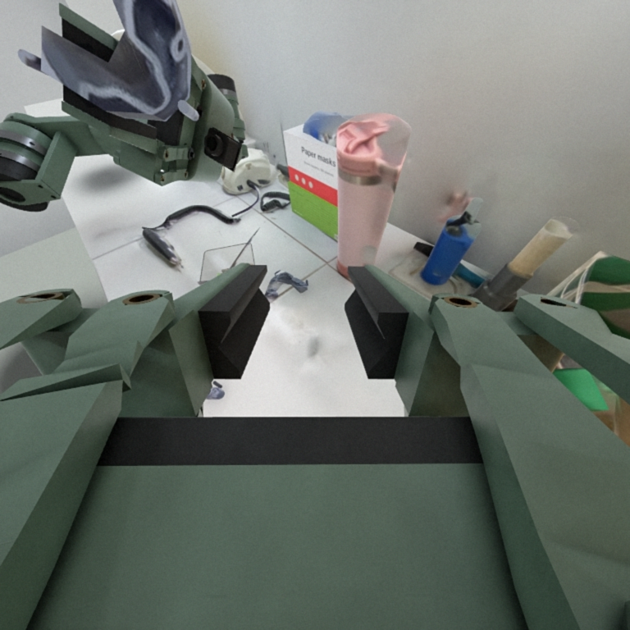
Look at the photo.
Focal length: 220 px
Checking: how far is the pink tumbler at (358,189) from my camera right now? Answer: 29.1 centimetres
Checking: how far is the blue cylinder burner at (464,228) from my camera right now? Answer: 32.1 centimetres
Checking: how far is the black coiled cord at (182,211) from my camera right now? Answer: 58.7 centimetres
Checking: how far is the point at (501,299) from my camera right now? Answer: 34.0 centimetres
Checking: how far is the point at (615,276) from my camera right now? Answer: 16.6 centimetres
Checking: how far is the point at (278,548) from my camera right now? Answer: 1.5 centimetres
